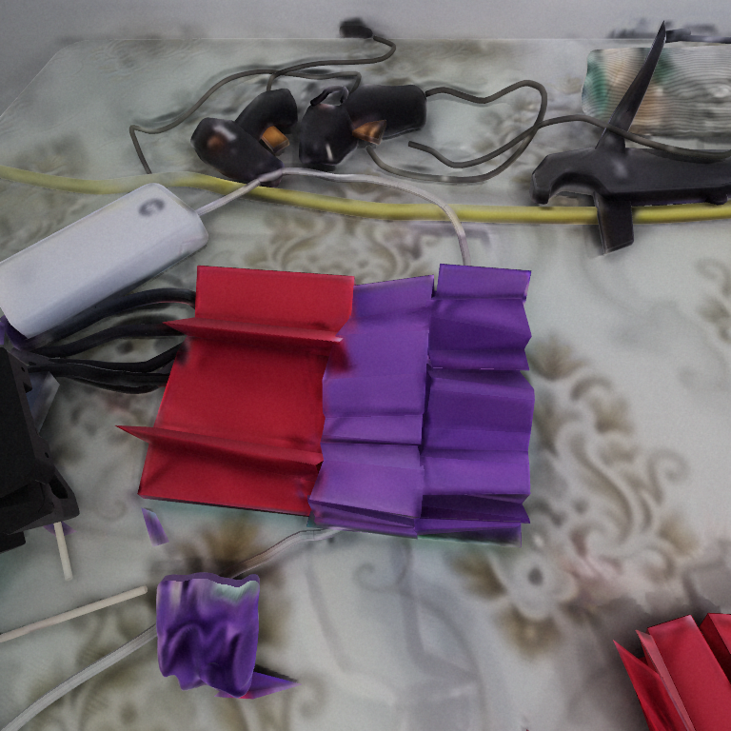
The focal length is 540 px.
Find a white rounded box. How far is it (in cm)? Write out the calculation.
Location: (54, 267)
Endpoints: (2, 310), (192, 209)
Span in the image = √((192 − 2)² + (310 − 209)²) = 215 px
True span ≈ 15.0 cm
Distance = focal length × true span ÷ span in the image = 540 × 15.0 ÷ 215 = 37.7 cm
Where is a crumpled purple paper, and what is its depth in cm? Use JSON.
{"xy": [210, 650], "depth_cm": 23.5}
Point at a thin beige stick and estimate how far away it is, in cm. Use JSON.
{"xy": [137, 593], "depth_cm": 28.7}
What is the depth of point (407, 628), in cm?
26.5
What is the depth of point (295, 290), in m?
0.341
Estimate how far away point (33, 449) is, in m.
0.208
